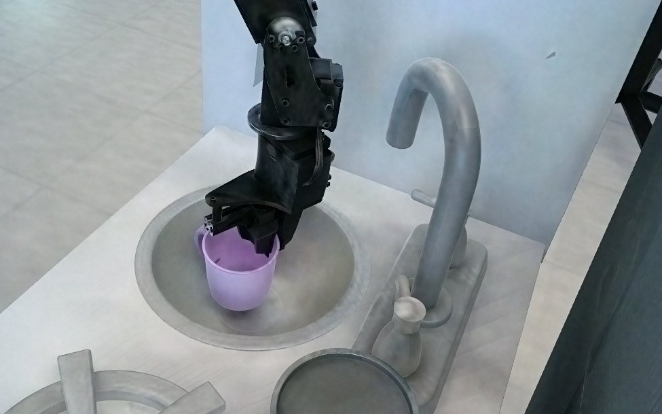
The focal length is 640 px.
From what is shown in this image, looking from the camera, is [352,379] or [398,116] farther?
[398,116]

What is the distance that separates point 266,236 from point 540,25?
0.222m

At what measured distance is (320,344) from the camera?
0.399 m

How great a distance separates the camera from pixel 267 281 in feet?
1.464

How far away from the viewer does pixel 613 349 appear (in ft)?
1.341

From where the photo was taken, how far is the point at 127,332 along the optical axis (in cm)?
38.9

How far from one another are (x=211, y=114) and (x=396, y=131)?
21.4 centimetres

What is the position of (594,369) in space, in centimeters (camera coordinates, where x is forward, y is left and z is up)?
(45.1, -18.5, -11.4)

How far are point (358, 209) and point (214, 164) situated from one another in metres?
0.124

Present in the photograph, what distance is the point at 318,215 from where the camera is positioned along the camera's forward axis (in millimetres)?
496

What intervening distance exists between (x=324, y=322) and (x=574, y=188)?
20.3 centimetres

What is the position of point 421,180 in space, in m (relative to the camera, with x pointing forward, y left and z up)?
(0.507, -0.072, 0.021)

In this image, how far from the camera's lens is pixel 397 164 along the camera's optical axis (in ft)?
1.668

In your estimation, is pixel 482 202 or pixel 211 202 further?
pixel 482 202

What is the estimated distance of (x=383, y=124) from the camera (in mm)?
492

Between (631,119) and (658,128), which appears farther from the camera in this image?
(631,119)

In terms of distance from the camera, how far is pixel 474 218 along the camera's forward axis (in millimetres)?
507

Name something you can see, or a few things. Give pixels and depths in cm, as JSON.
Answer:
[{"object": "spout", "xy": [440, 241], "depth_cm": 36.4}, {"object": "tap handle", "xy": [394, 340], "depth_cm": 35.3}]
